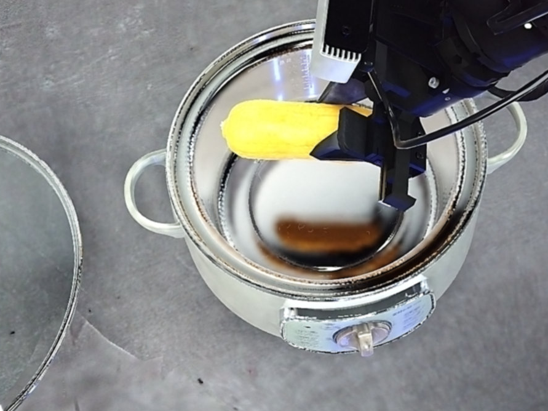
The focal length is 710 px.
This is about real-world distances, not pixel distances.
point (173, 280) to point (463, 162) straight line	27.5 cm
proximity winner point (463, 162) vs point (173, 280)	point (463, 162)
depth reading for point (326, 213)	59.3 cm
